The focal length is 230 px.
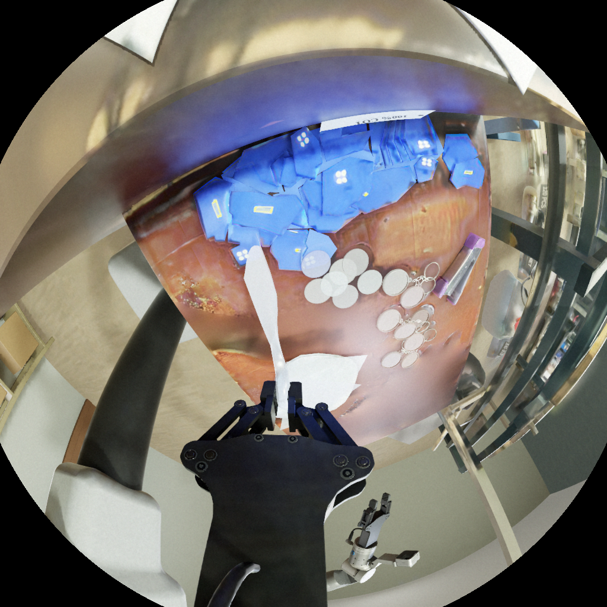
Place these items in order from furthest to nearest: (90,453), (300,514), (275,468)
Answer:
(90,453), (275,468), (300,514)

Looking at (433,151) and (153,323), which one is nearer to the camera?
(433,151)

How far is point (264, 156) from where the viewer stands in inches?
7.64

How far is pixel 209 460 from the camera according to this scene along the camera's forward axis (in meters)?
0.081

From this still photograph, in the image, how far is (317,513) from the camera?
0.060 metres

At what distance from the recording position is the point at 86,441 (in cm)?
21.1

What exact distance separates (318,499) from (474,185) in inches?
14.99

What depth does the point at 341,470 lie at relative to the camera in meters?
0.079

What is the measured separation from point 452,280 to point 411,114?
23.7 cm

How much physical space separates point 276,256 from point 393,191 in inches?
6.21

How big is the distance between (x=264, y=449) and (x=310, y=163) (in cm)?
23.8

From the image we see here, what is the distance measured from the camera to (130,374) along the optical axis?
35.5 centimetres

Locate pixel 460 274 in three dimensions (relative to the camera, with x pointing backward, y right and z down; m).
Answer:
(-0.295, 0.242, -0.045)

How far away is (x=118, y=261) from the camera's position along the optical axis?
65.9 centimetres

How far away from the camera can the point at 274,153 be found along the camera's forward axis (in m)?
0.194

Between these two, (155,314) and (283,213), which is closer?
(283,213)

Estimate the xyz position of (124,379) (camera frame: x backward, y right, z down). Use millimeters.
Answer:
(-339, -350, 148)
